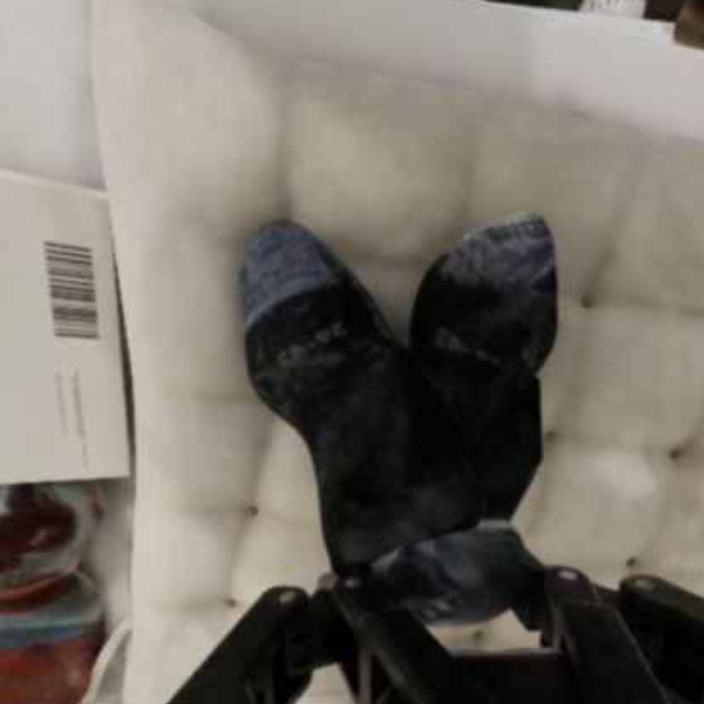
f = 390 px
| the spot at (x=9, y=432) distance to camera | 18.5 cm |
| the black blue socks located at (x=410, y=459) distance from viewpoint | 11.8 cm |
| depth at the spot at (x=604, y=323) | 18.5 cm |
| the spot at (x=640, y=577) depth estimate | 9.8 cm |
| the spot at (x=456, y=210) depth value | 17.6 cm |
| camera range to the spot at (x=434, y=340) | 14.2 cm |
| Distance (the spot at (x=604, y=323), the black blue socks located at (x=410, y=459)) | 12.3 cm |
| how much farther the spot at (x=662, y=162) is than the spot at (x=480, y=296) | 4.2 cm |
